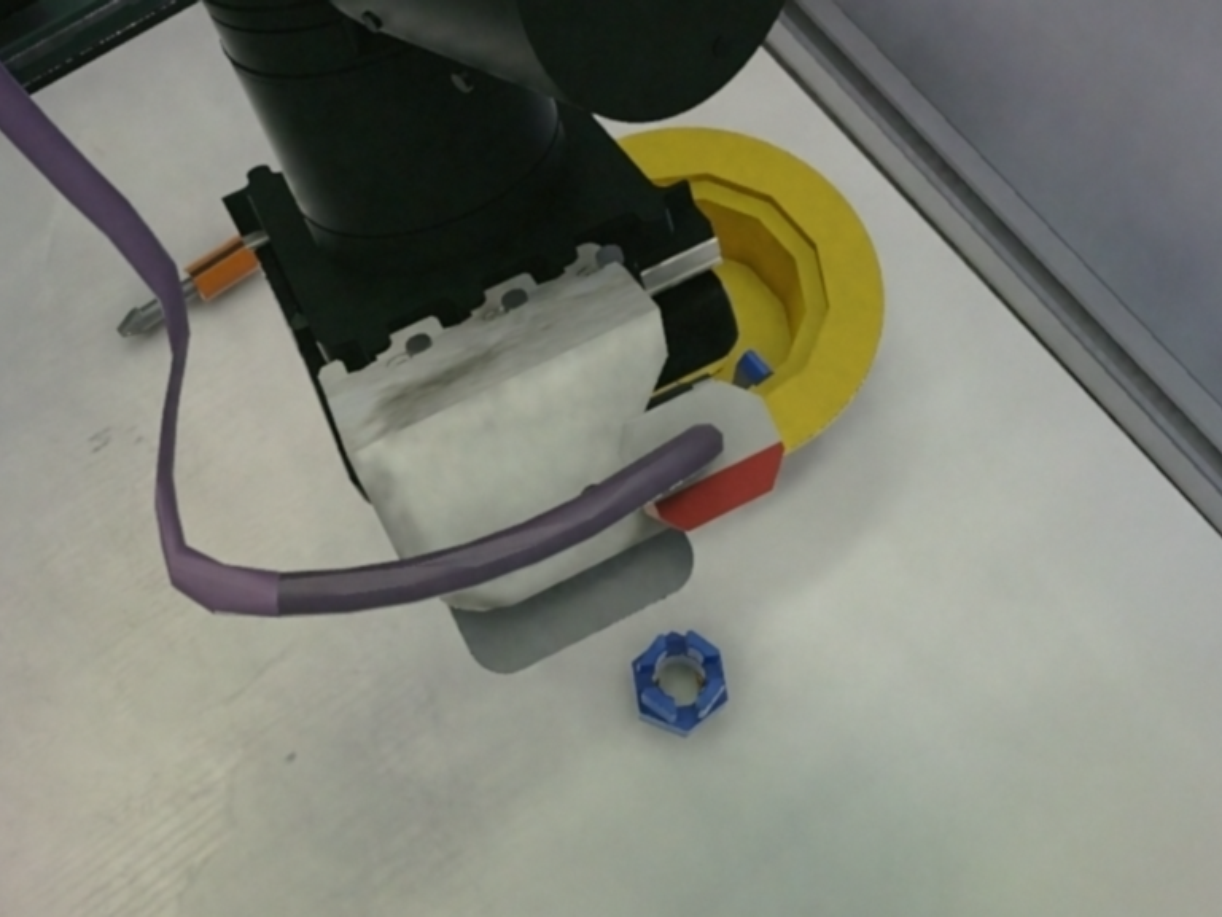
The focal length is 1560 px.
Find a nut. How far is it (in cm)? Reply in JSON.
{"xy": [664, 715], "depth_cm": 49.4}
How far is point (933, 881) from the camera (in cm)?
49.4
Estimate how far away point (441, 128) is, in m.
0.290
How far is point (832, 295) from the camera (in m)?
0.489
